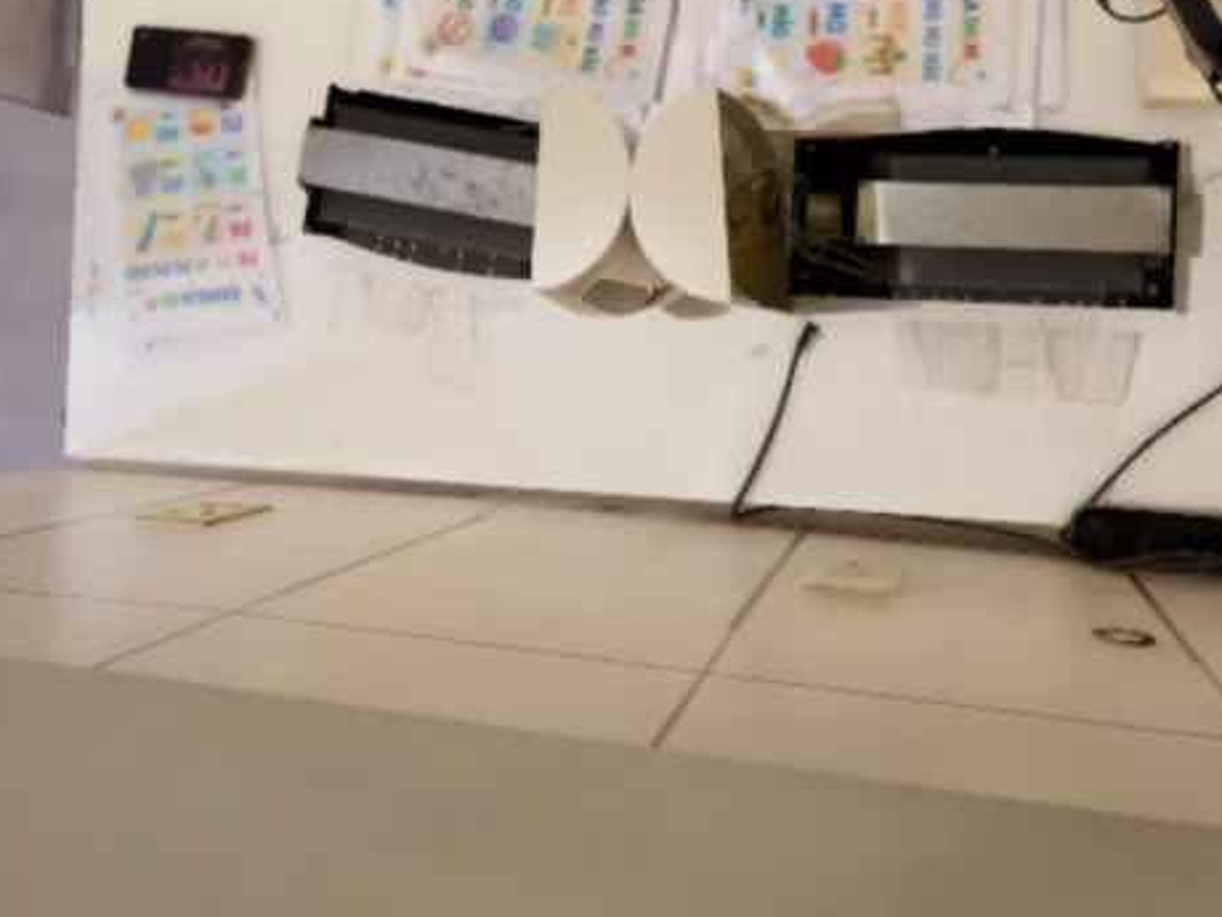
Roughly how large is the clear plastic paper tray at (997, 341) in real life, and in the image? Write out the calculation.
Physical size ≈ 18.9 cm
Opposite edges: (895, 335), (1094, 342)
Size in pixels = √((1094 − 895)² + (342 − 335)²) = 199 px
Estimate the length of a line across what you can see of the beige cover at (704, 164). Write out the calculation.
Physical size ≈ 16.0 cm
Opposite edges: (699, 88), (714, 299)
Size in pixels = √((714 − 699)² + (299 − 88)²) = 212 px
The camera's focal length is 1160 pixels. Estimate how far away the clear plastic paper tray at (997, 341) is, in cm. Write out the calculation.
Depth = focal length × physical size ÷ size in pixels = 1160 × 18.9 ÷ 199 = 110.2 cm
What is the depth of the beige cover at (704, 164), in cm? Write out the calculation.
Depth = focal length × physical size ÷ size in pixels = 1160 × 16.0 ÷ 212 = 87.5 cm
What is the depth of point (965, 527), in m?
1.282
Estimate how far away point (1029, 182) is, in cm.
113.4
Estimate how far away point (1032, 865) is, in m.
0.475
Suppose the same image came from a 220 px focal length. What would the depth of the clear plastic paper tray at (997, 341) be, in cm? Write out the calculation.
Depth = focal length × physical size ÷ size in pixels = 220 × 18.9 ÷ 199 = 20.9 cm
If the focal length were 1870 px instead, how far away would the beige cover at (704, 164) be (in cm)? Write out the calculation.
Depth = focal length × physical size ÷ size in pixels = 1870 × 16.0 ÷ 212 = 141.1 cm
